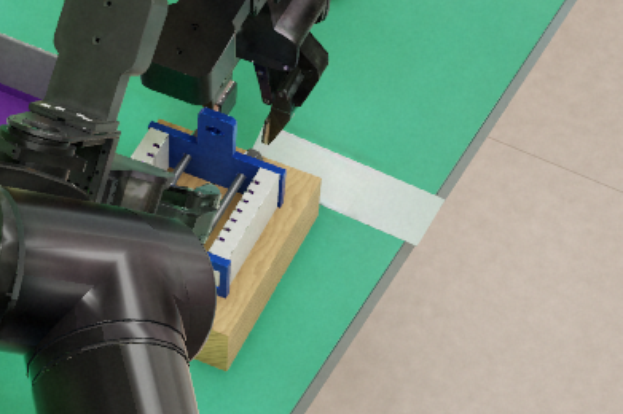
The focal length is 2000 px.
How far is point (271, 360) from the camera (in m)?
1.32
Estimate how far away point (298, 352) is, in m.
1.32
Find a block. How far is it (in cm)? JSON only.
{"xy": [263, 282], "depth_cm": 131.9}
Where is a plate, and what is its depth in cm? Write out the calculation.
Location: (209, 148)
Edges: (150, 123), (286, 173)
Apparent size = sqrt((286 - 150)**2 + (173 - 123)**2) = 145 px
Physical size ~ 10.0 cm
Depth = focal length * physical size / apparent size = 2000 * 10.0 / 145 = 137.9 cm
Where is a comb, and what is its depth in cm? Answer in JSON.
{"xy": [252, 209], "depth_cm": 130.3}
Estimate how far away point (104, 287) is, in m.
0.92
